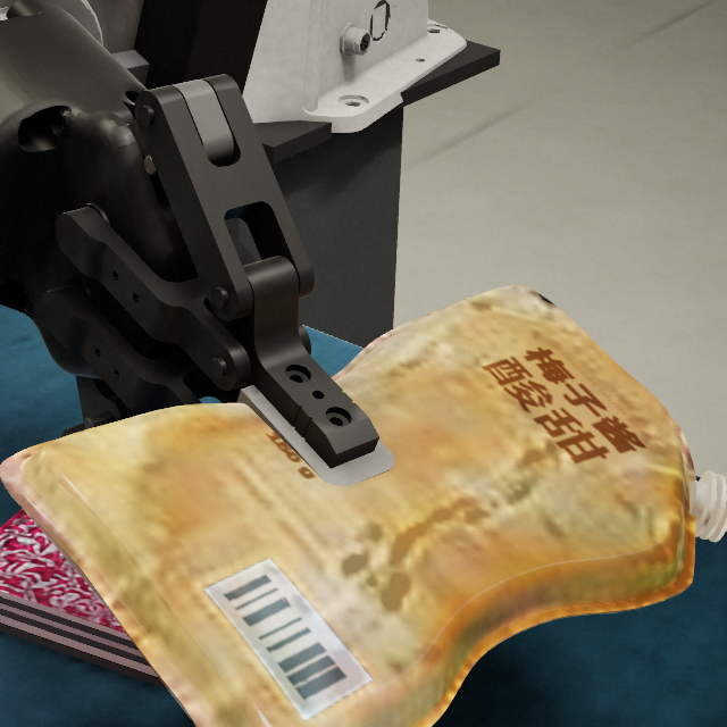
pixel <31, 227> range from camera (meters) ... 0.484
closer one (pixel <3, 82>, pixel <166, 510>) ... pixel <166, 510>
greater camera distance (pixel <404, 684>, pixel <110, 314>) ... pixel <110, 314>
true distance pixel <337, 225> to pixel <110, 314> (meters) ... 0.540
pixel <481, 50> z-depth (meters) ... 1.046
